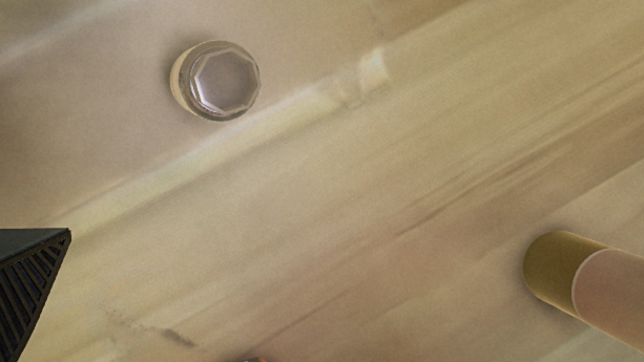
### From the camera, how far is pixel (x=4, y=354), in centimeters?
around 16.0 cm

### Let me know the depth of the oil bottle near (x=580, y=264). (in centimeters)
around 42.5 cm

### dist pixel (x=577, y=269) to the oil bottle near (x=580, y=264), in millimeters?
around 3 mm

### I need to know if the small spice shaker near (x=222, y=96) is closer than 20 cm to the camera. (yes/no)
no

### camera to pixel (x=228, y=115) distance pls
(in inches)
around 14.0 in

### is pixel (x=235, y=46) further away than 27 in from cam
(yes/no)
no

